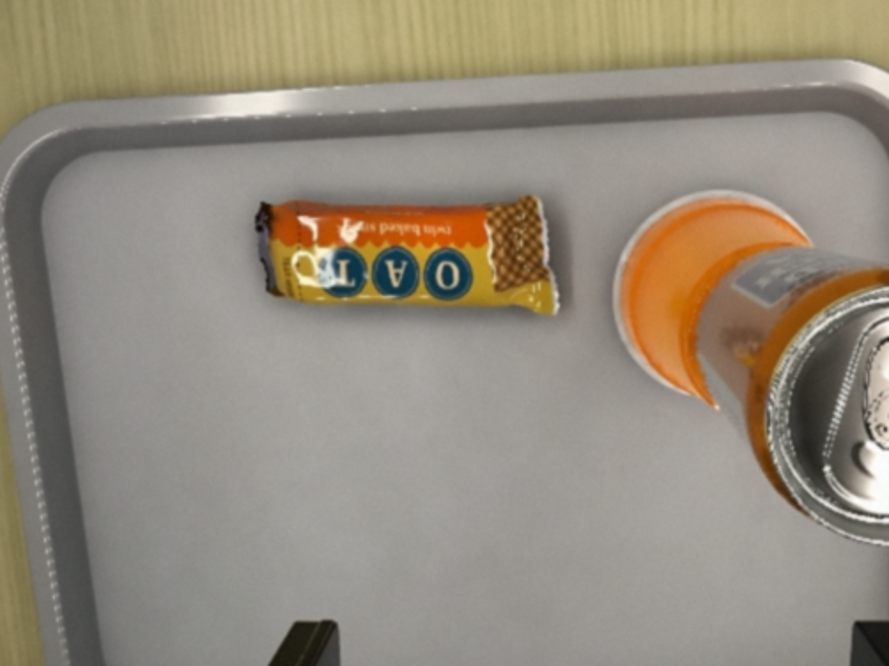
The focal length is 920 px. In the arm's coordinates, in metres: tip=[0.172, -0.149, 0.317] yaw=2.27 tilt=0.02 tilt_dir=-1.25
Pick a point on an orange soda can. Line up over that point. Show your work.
Orange soda can: at (863, 422)
Where the gripper would land: (581, 372)
Error right in the picture ≈ 0.055 m
Error up in the picture ≈ 0.033 m, after correcting for the viewing angle (in raw pixels, the point is below the landing spot)
Picture right, in the arm's axes = (cos(yaw), sin(yaw)) = (cos(2.27), sin(2.27)) = (-0.644, 0.765)
Picture up, in the arm's axes = (-sin(yaw), cos(yaw)) = (-0.765, -0.644)
Move = error right × picture right + error up × picture up = 0.055 × (-0.644, 0.765) + 0.033 × (-0.765, -0.644) = (-0.061, 0.021) m
New position = tip + move = (0.172, -0.149) + (-0.061, 0.021) = (0.111, -0.128) m
Distance to move = √((-0.061)² + 0.021²) = 0.065 m
Lined up already (within 0.02 m)? 0.065 ≥ 0.02, so no
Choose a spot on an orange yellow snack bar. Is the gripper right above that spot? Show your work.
Orange yellow snack bar: at (301, 243)
Where the gripper would land: (581, 372)
Error right in the picture ≈ -0.117 m
Error up in the picture ≈ 0.059 m
Picture right, in the arm's axes = (cos(yaw), sin(yaw)) = (cos(2.27), sin(2.27)) = (-0.644, 0.765)
Picture up, in the arm's axes = (-sin(yaw), cos(yaw)) = (-0.765, -0.644)
Move = error right × picture right + error up × picture up = -0.117 × (-0.644, 0.765) + 0.059 × (-0.765, -0.644) = (0.030, -0.128) m
New position = tip + move = (0.172, -0.149) + (0.030, -0.128) = (0.202, -0.277) m
Distance to move = √(0.030² + (-0.128)²) = 0.131 m
Lined up (within 0.02 m)? 0.131 ≥ 0.02, so no
